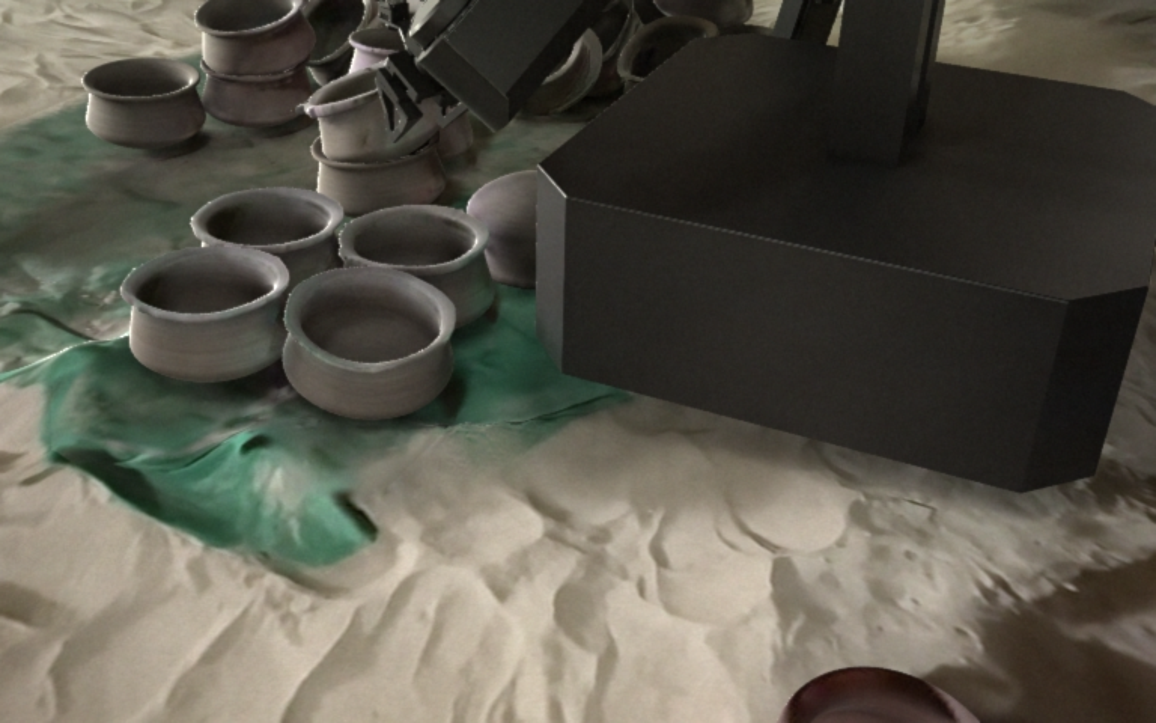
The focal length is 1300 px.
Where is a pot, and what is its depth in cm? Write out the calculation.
Location: (146, 92)
Edge pixels: (87, 109), (200, 96)
Span in pixels = sqrt((200 - 87)**2 + (109 - 96)**2) = 114 px
True span ~ 16.9 cm
Distance from the camera = focal length * true span / span in pixels = 1300 * 16.9 / 114 = 192.7 cm
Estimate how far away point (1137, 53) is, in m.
2.592
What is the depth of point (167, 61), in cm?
209.6
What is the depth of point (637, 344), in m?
1.345
